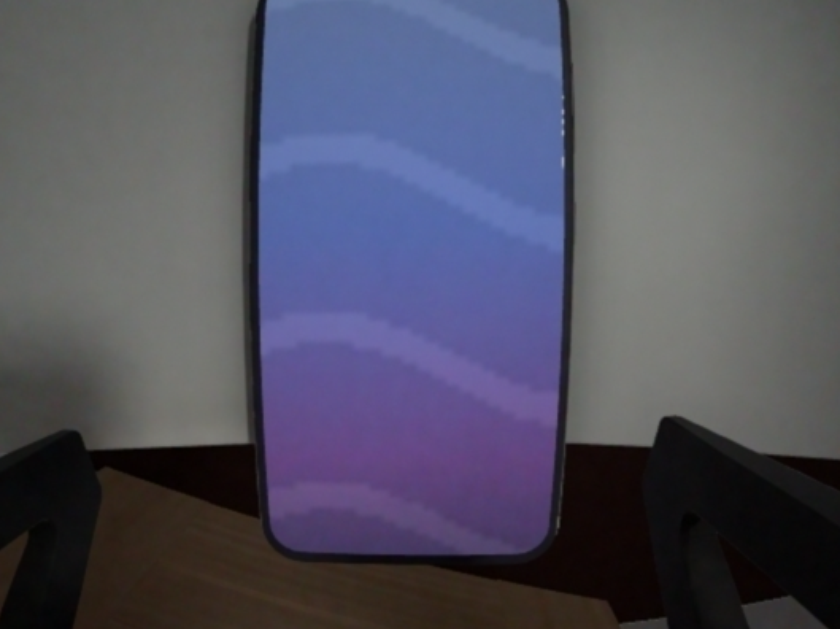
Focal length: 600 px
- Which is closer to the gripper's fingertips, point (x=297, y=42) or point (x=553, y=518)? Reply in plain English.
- closer: point (x=553, y=518)
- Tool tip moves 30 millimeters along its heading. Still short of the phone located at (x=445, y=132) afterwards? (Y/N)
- Y
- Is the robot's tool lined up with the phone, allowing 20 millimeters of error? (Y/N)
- N
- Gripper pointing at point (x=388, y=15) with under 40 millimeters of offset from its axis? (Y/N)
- N
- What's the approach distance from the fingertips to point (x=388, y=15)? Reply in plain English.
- 69 millimeters in the pointing direction.
